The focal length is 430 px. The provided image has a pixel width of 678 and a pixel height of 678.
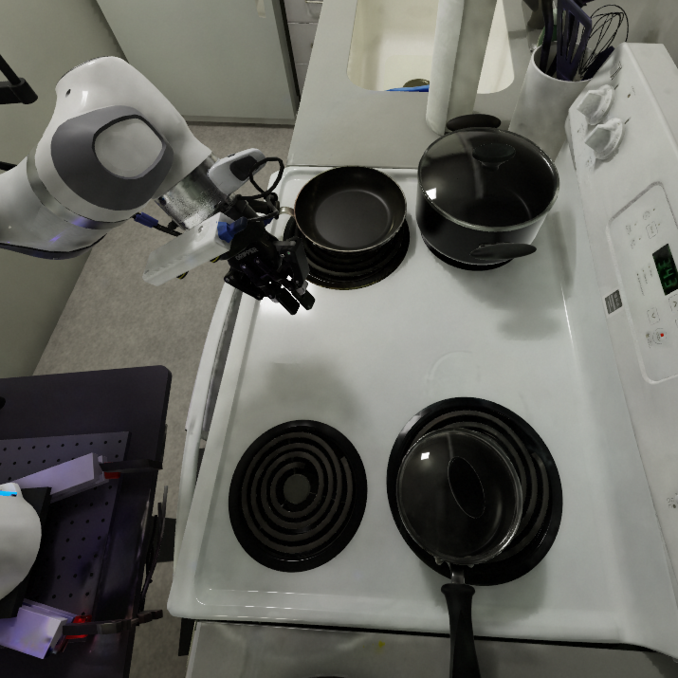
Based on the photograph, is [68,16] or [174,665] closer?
[174,665]

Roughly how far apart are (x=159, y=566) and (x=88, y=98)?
1.44 metres

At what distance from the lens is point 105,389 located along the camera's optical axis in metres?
0.89

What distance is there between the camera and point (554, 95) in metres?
0.67

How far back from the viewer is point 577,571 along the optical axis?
0.55 meters

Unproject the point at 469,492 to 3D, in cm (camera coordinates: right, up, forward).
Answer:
(14.5, -16.5, 47.8)

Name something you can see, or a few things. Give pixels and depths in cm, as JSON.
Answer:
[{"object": "small black frying pan", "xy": [338, 224], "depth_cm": 78.3}, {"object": "oven door", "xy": [192, 465], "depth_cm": 71.5}]

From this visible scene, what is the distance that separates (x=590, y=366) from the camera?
0.63 metres

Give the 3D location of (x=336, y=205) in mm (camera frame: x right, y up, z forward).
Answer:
(-3, 259, 802)

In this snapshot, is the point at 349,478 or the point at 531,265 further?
the point at 531,265

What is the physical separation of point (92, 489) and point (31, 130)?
1.50 metres

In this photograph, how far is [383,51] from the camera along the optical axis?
51.31 inches

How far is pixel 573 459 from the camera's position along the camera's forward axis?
1.968 feet

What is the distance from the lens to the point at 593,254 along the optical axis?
0.57 meters

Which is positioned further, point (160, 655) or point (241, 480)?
point (160, 655)

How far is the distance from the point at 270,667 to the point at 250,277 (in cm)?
46.1

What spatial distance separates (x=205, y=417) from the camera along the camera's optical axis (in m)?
0.75

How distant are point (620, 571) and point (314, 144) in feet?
2.90
